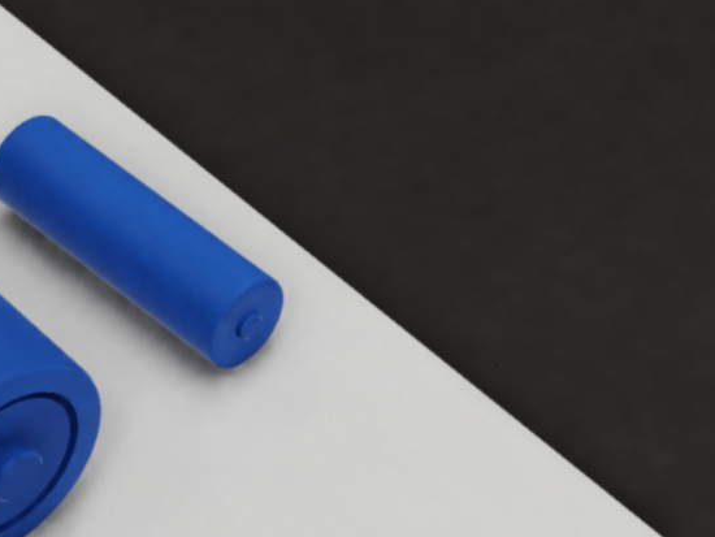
Input: From the image, estimate how long the thin blue cylinder at 40,187 really is.
Output: ~0.051 m
Input: How far off is the thin blue cylinder at 40,187 from whoever took this picture?
Output: ~0.496 m
Input: Width of the thin blue cylinder at 40,187 please.
Output: ~0.015 m
